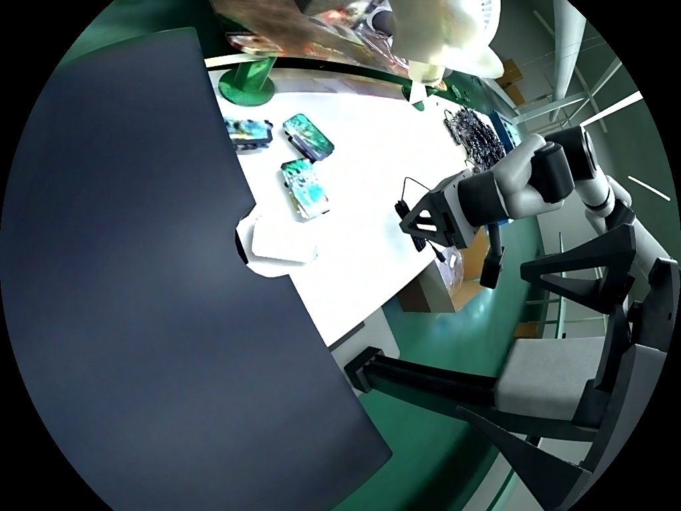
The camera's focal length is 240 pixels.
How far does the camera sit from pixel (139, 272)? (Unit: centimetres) Estimated at 8.7 cm.
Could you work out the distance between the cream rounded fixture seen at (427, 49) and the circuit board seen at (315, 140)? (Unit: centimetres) Around 16.2 cm.
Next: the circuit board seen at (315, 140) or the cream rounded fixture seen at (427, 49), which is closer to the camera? The cream rounded fixture is closer.
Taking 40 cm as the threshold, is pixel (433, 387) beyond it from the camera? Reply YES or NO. YES
